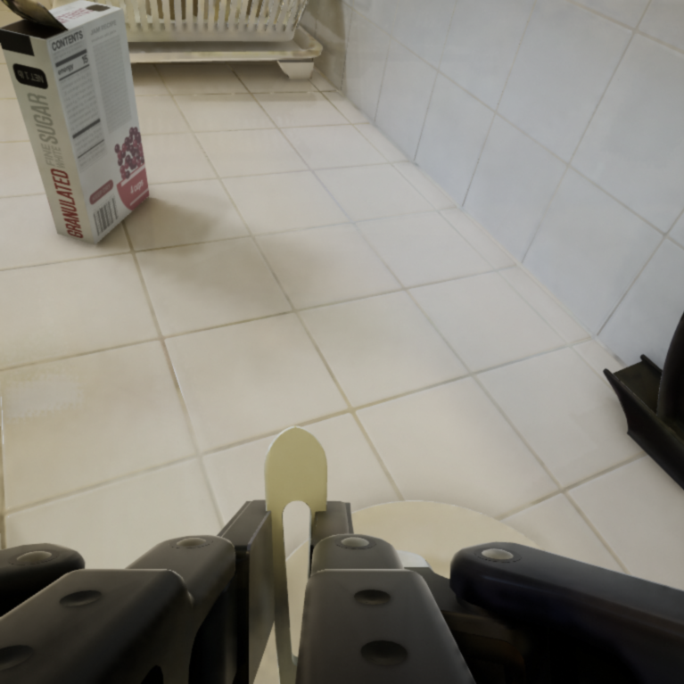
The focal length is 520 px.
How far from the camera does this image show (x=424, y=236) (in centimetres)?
55.9

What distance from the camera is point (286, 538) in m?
0.310

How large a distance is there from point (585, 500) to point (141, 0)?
2.520 ft

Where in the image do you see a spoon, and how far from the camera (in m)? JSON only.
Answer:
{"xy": [286, 454], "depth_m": 0.103}

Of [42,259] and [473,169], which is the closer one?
[42,259]

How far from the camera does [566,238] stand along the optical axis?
19.23 inches

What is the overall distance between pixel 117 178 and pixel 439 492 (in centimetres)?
38.7

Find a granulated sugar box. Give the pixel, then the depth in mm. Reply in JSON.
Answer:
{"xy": [104, 173], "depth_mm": 451}

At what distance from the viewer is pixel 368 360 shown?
420 mm

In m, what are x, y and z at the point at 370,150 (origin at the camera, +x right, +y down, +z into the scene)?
(0.038, -0.252, 0.684)

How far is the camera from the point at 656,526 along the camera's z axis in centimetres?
35.3

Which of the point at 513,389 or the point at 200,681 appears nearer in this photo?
the point at 200,681

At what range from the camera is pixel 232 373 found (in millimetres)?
390

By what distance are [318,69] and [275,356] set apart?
0.640m

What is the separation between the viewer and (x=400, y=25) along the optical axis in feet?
2.097

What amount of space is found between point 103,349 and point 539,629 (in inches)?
15.15

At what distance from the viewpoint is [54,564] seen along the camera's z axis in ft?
0.211

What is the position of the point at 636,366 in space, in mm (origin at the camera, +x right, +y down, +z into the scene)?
(238, 20, 420)

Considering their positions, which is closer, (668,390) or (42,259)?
(668,390)
